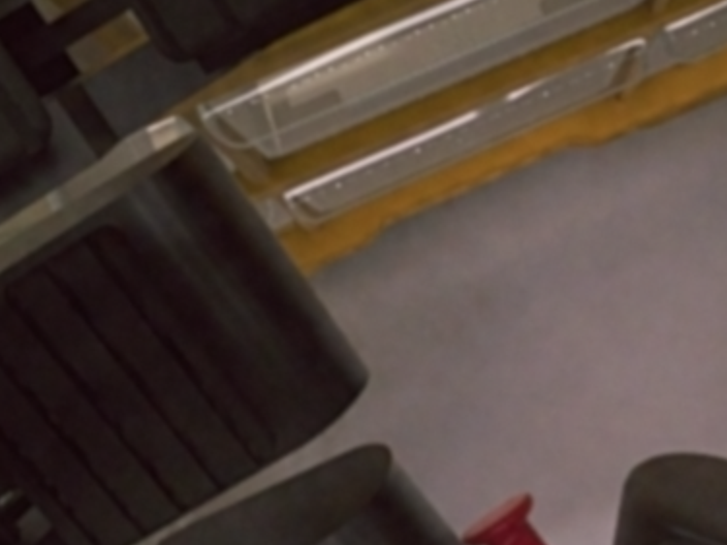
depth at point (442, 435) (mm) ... 434
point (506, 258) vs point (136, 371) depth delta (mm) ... 355
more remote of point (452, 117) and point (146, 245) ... point (452, 117)
